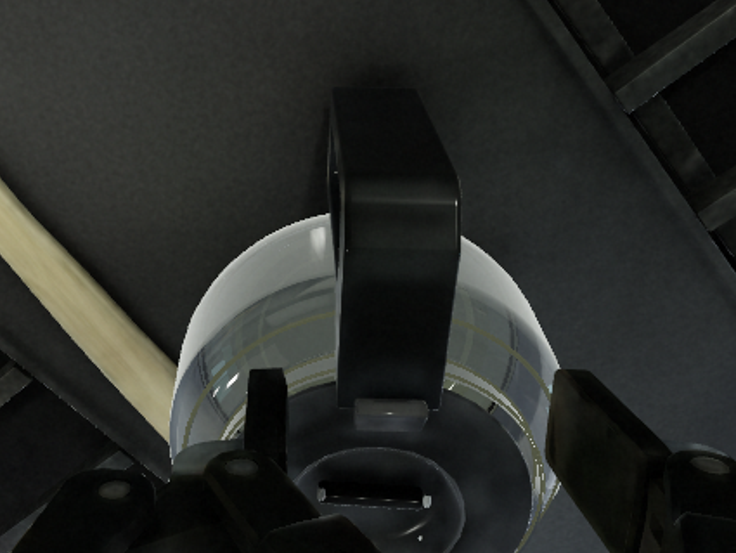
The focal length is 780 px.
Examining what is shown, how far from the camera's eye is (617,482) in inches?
5.56

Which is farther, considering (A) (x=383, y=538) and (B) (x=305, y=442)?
(A) (x=383, y=538)

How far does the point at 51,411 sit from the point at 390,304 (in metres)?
0.25

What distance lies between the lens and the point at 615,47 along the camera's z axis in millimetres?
283

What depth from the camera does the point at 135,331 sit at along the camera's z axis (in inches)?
11.56

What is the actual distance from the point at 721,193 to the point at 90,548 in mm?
258

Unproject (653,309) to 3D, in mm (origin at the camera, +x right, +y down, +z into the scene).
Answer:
(107, 12, 313)

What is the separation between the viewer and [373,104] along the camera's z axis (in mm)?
232

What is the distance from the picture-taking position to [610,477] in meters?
0.14

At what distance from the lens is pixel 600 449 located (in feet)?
0.48

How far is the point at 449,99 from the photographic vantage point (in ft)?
0.87

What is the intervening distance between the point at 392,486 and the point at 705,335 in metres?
0.16

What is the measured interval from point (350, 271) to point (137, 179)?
12.0cm

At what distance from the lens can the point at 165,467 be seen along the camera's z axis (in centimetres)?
33.1

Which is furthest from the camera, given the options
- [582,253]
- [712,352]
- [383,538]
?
[712,352]

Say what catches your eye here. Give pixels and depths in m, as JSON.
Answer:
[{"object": "cast iron grate", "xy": [695, 39], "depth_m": 0.258}]

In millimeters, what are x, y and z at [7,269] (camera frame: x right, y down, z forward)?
(-135, -3, 281)

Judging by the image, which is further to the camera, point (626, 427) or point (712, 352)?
point (712, 352)
